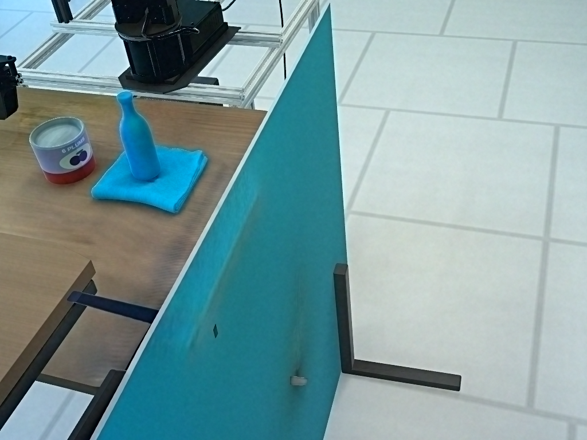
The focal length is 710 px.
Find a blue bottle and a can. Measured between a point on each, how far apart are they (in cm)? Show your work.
Blue bottle: at (137, 152), depth: about 80.5 cm
Can: at (62, 140), depth: about 85.2 cm
Difference across the image: about 10.1 cm
Depth difference = 85.2 - 80.5 = 4.7 cm
Distance = sqrt(difference across the image^2 + depth difference^2) = sqrt(10.1^2 + 4.7^2) = 11.1 cm
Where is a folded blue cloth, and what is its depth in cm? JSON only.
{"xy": [177, 162], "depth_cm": 85.8}
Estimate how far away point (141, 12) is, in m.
1.07
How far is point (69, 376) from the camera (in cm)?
64.4
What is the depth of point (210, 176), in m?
0.85
